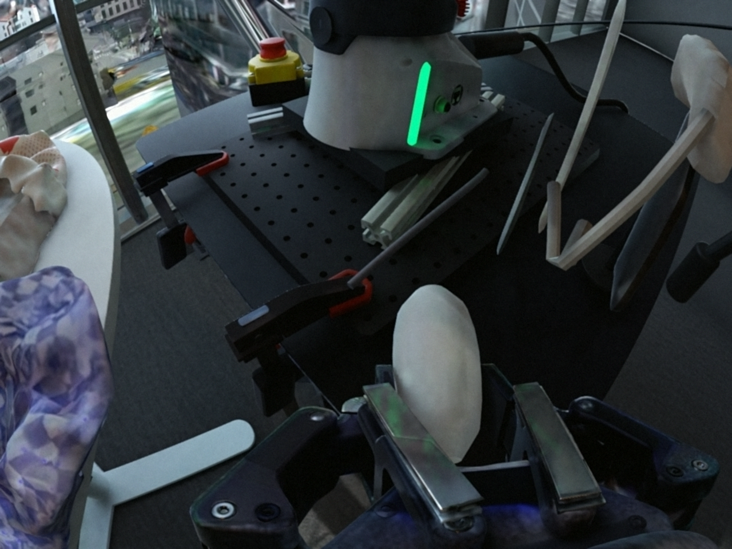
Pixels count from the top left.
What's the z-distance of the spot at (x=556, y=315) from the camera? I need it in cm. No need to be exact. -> 28 cm
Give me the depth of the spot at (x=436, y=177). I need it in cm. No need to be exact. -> 33 cm
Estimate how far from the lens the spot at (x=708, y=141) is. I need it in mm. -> 119 mm
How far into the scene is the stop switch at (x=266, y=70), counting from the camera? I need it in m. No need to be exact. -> 0.45 m
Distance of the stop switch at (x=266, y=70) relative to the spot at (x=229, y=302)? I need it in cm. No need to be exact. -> 85 cm
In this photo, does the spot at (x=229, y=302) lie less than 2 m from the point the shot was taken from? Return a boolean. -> true
